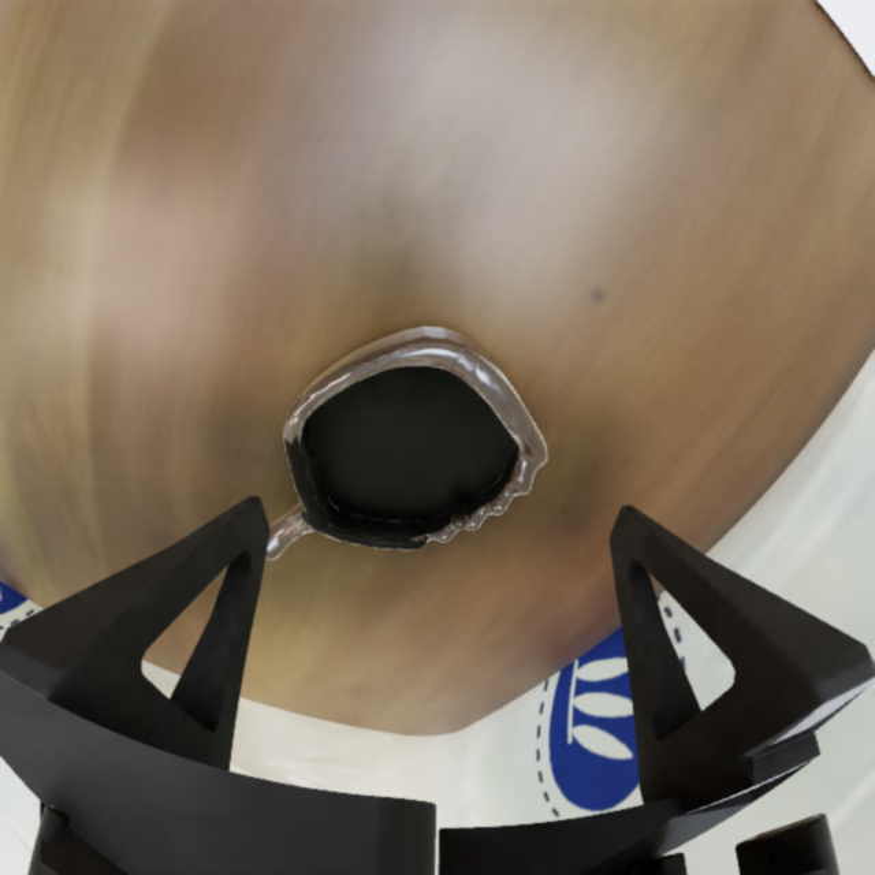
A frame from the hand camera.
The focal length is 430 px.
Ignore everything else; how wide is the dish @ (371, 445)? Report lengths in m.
Close to 0.071 m.
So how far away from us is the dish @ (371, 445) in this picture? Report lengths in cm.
The dish @ (371, 445) sits about 12.7 cm away.
